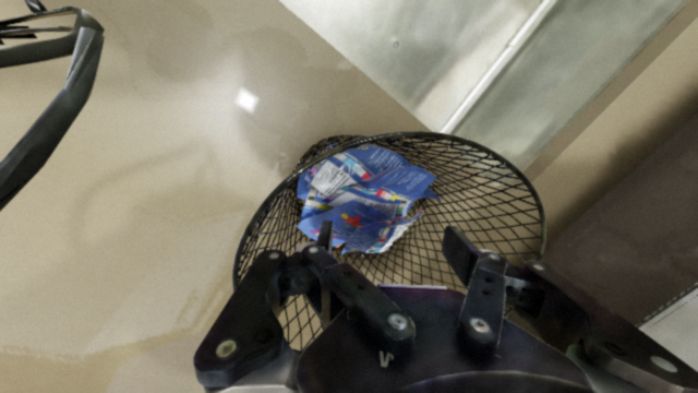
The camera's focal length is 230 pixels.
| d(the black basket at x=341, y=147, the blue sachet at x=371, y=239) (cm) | 13 |
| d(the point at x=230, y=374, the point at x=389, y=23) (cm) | 45 |
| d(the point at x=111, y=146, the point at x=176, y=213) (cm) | 7 |
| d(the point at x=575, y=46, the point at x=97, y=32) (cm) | 47 |
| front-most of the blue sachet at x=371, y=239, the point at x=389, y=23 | blue sachet at x=371, y=239 |
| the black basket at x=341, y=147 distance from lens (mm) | 98 |
